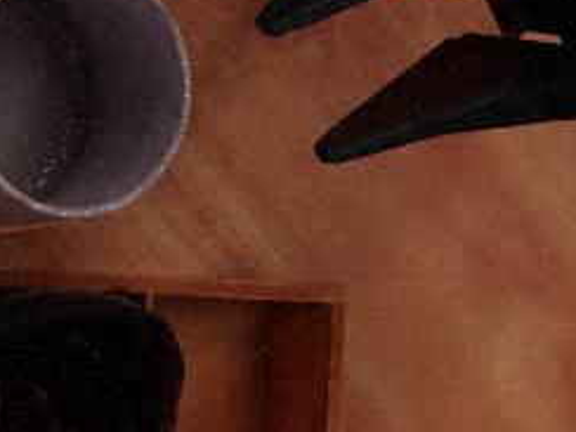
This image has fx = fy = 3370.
Estimate the distance between the camera and the point at (62, 414). 4 feet
What's the depth of the dark rolled cloth at (116, 378) in this frame? 4 feet
which one closer to camera, the point at (140, 308) or the point at (480, 336)? the point at (140, 308)
More than 10 feet between the camera and the light purple cup at (12, 138)? no
Camera-to-point at (69, 93) range? 4 feet
Which is nearer in depth, the point at (537, 8) or the point at (558, 270)? the point at (537, 8)
At what distance from the camera does the point at (38, 34) appear? 4 feet
